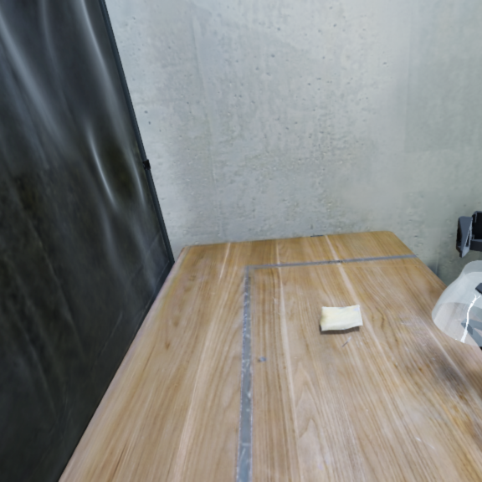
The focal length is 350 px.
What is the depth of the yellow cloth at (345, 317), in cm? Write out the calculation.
Actual size ≈ 8.3 cm
Edges: (320, 319), (361, 316)
Size in the image = √((361 − 320)² + (319 − 316)²) = 41 px
Depth = focal length × actual size / size in the image = 350 × 8.3 / 41 = 70.9 cm
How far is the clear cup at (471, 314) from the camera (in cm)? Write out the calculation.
Actual size ≈ 12.3 cm
Edges: (471, 262), (471, 344)
Size in the image = 344 − 262 = 82 px
Depth = focal length × actual size / size in the image = 350 × 12.3 / 82 = 52.5 cm
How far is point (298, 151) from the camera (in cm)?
116.2
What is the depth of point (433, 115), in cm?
107.5
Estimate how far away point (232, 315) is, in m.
0.847
